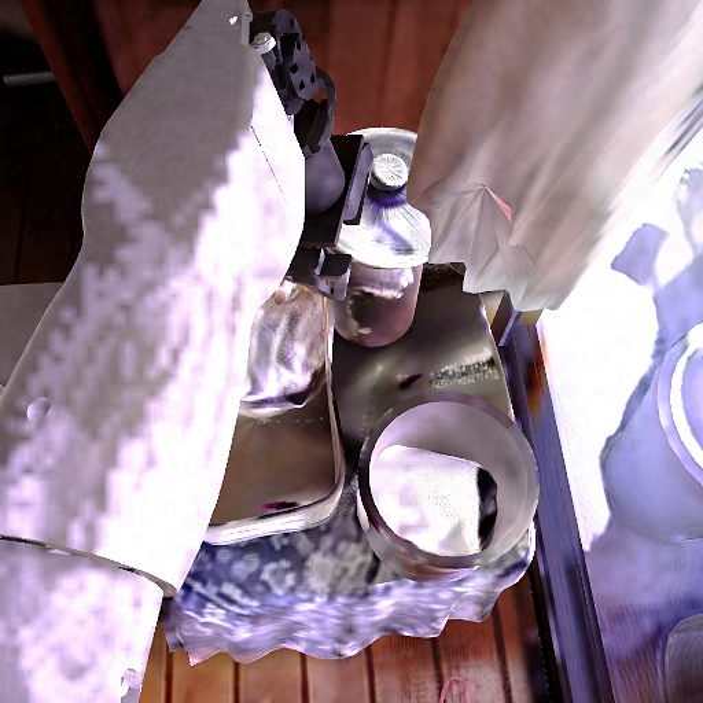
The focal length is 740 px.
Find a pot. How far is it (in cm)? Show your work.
Location: (435, 415)
Edge pixels: (434, 391), (463, 576)
Span in pixels = sqrt((463 - 434)**2 + (576 - 391)**2) = 187 px
True span ~ 20.5 cm
Distance = focal length * true span / span in pixels = 740 * 20.5 / 187 = 81.1 cm
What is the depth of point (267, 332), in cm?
85.8
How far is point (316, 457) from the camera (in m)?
0.939
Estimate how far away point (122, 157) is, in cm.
37.9
